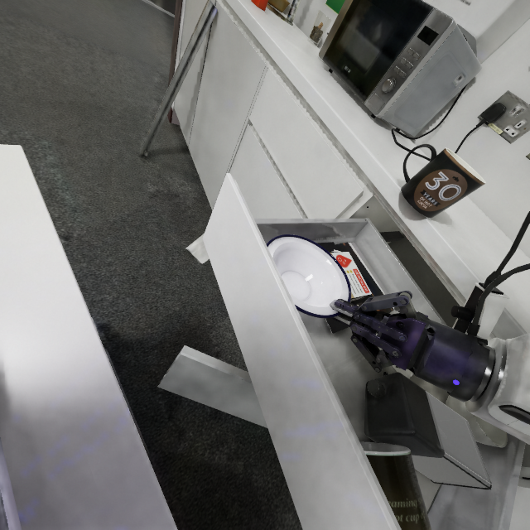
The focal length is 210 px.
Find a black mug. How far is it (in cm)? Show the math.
Position in the image: (442, 188)
Edge pixels: (416, 145), (453, 203)
Apparent size = √((453 − 416)² + (203 − 145)²) = 69 px
Physical size ≈ 12.5 cm
Depth = focal length × physical size / apparent size = 210 × 12.5 / 69 = 38.0 cm
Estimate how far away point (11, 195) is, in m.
0.249
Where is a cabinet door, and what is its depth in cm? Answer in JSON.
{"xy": [224, 70], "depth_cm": 98.4}
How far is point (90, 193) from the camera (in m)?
1.102
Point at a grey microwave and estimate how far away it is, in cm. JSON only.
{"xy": [426, 49], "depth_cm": 58.7}
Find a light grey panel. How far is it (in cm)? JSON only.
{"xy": [186, 373], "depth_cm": 42.5}
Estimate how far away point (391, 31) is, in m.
0.651
